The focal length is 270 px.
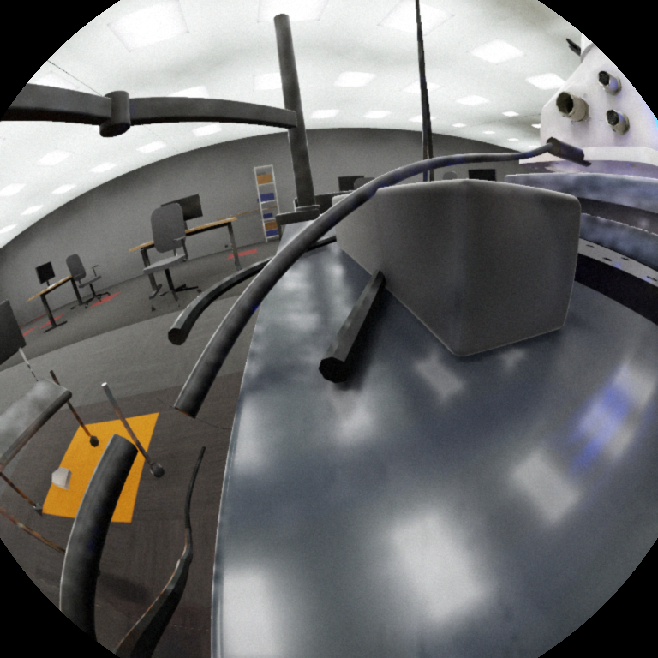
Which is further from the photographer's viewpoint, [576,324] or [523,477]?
[576,324]

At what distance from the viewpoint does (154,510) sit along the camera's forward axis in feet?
2.086

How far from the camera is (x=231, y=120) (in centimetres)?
30.1

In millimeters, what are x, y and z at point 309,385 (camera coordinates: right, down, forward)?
(-4, 11, 52)

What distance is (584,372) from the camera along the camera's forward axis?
3.9 centimetres

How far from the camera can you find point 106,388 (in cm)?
59.8

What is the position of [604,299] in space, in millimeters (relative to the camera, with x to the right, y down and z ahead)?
(110, -12, 66)

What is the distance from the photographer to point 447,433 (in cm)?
3.7

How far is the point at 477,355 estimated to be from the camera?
0.053 meters

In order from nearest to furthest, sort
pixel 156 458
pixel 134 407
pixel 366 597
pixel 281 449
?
pixel 366 597 < pixel 281 449 < pixel 156 458 < pixel 134 407

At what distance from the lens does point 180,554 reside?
506 mm

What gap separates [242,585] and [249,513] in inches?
0.41

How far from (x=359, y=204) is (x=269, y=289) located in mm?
40

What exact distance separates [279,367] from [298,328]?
0.019 meters

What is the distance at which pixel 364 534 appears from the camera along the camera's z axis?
25 millimetres

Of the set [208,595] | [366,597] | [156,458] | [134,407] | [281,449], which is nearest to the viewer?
[366,597]

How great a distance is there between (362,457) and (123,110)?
376 millimetres

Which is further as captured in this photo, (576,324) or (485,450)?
(576,324)

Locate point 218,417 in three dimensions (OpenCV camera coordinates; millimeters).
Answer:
(-480, 386, 1060)

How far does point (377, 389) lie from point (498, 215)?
3.9cm

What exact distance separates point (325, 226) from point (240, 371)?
1402mm

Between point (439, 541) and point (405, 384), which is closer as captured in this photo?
point (439, 541)

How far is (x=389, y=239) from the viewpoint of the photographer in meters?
0.077
